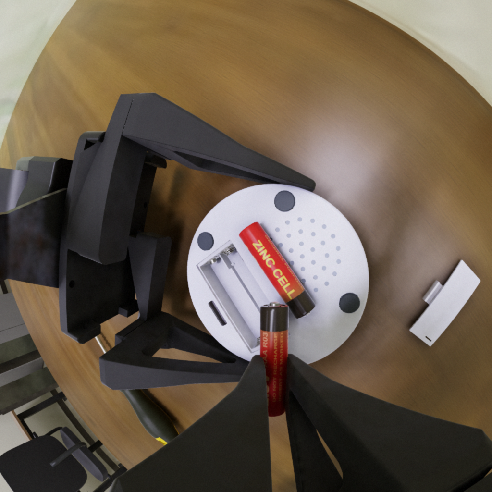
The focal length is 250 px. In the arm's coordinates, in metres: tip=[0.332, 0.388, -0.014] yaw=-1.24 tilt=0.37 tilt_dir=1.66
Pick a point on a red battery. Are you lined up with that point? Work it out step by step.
Red battery: at (263, 248)
Where the gripper would land: (284, 342)
Error right in the picture ≈ -0.008 m
Error up in the picture ≈ 0.046 m
Picture right, in the arm's axes = (cos(yaw), sin(yaw)) = (cos(-1.24), sin(-1.24)) = (0.325, -0.946)
Picture up, in the arm's axes = (-sin(yaw), cos(yaw)) = (0.946, 0.325)
Move = error right · picture right + error up · picture up = -0.008 · (0.325, -0.946) + 0.046 · (0.946, 0.325) = (0.041, 0.023) m
Goal = tip + move = (0.332, 0.388) + (0.041, 0.023) = (0.373, 0.411) m
Length of the move = √(0.041² + 0.023²) = 0.047 m
Lined up (within 0.02 m)? 0.047 ≥ 0.02, so no
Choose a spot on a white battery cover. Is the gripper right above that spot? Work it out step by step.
White battery cover: at (461, 280)
Where the gripper would land: (284, 342)
Error right in the picture ≈ 0.103 m
Error up in the picture ≈ 0.026 m
Picture right, in the arm's axes = (cos(yaw), sin(yaw)) = (cos(-1.24), sin(-1.24)) = (0.325, -0.946)
Picture up, in the arm's axes = (-sin(yaw), cos(yaw)) = (0.946, 0.325)
Move = error right · picture right + error up · picture up = 0.103 · (0.325, -0.946) + 0.026 · (0.946, 0.325) = (0.058, -0.089) m
Goal = tip + move = (0.332, 0.388) + (0.058, -0.089) = (0.390, 0.299) m
Length of the move = √(0.058² + (-0.089)²) = 0.106 m
Lined up (within 0.02 m)? 0.106 ≥ 0.02, so no
